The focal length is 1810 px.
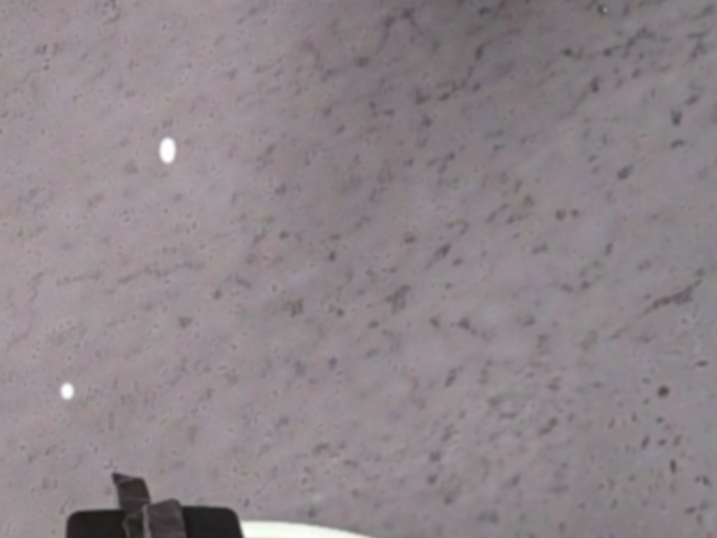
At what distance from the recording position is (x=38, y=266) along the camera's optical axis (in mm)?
459

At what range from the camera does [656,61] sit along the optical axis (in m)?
0.374

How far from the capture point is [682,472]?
0.330m

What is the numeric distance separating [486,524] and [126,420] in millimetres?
104

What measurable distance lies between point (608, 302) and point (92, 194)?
157 millimetres

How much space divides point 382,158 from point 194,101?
2.63 inches

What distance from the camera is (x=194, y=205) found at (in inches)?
17.12

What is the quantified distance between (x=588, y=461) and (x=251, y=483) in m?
0.079

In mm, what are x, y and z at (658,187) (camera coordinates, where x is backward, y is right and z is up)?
(-361, 57, 15)

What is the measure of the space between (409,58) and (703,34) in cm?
7.1

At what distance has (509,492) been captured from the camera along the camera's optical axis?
0.348m

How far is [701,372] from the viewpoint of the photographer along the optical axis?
33.7 centimetres

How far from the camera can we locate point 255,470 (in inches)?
15.23

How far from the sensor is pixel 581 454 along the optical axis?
1.126 feet

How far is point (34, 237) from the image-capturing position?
18.31 inches

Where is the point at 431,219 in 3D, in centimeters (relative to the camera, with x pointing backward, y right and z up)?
(-39.0, 1.5, 1.0)

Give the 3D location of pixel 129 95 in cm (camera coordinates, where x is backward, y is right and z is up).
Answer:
(-46.7, -5.9, 4.5)
